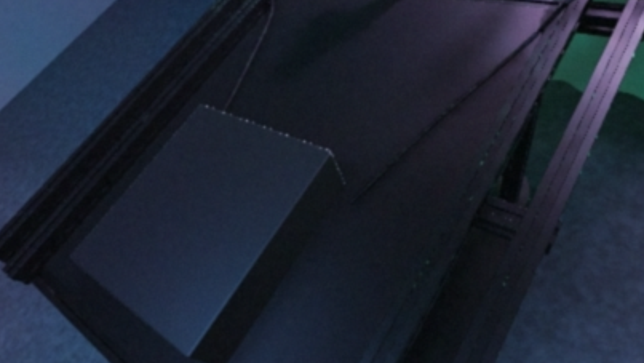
Input: What depth does the camera see pixel (x=484, y=59) at? Tell me briefly.
Output: In camera coordinates, pixel (x=484, y=59) has a depth of 55.4 cm.
Input: What's the depth to pixel (x=612, y=271)? Tell me briefly.
Output: In camera coordinates, pixel (x=612, y=271) has a depth of 99.0 cm.
Input: Estimate depth: pixel (x=274, y=123). Tell me briefly.
Output: Relative to the camera, pixel (x=274, y=123) sits at a depth of 60.7 cm.
Input: For this image, determine the depth of pixel (x=630, y=130). Tell me briefly.
Output: From the viewpoint of this photo, pixel (x=630, y=130) is 118.3 cm away.
